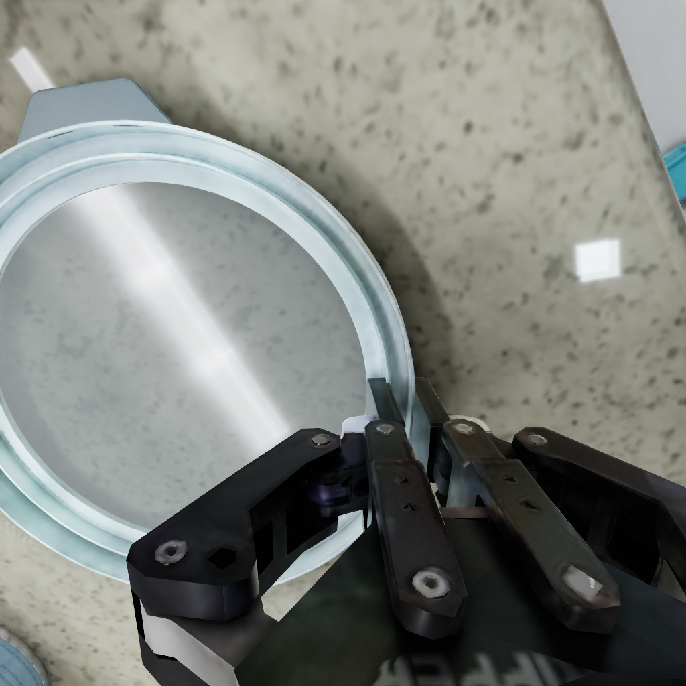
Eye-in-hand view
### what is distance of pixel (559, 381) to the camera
About 6.9 inches.

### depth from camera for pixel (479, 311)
About 6.6 inches.

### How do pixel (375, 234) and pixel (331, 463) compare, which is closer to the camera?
Pixel (331, 463).

